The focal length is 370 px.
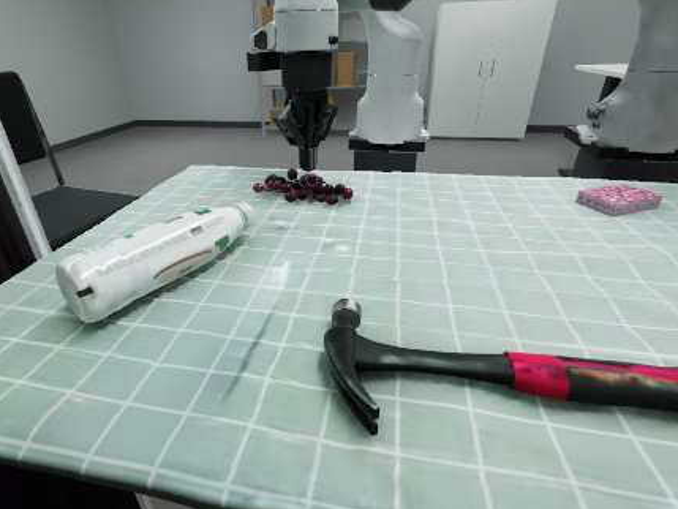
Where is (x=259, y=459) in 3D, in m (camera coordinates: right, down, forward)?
(-0.050, 0.125, 0.229)

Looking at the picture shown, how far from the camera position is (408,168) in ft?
2.828

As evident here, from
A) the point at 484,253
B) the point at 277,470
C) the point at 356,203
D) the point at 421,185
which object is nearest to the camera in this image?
the point at 277,470

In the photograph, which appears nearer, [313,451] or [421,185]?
[313,451]

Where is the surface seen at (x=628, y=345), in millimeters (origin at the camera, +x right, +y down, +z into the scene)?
(226, 71, 327)

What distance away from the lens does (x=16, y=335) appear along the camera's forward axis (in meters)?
0.309

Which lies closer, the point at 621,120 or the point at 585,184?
the point at 585,184

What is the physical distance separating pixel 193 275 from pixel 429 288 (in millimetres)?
251

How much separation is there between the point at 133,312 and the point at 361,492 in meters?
0.258

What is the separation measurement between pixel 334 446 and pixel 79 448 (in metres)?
0.163

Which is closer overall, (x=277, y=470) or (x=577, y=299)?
(x=277, y=470)

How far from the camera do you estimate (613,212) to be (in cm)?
54.7

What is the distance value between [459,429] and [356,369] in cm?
7.4

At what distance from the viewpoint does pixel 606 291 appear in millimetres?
392

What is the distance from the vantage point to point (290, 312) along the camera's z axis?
1.156 ft

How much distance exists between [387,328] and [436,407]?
8.4cm

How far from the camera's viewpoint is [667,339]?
1.106 feet

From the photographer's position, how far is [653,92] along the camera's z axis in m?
0.740

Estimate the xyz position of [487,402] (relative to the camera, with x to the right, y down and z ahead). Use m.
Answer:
(0.099, 0.101, 0.274)

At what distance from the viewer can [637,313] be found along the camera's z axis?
36.6cm

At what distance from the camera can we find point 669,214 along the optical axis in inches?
22.13

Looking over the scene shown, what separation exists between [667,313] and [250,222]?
419mm

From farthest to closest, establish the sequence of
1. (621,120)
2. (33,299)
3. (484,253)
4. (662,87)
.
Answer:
(621,120) → (662,87) → (484,253) → (33,299)
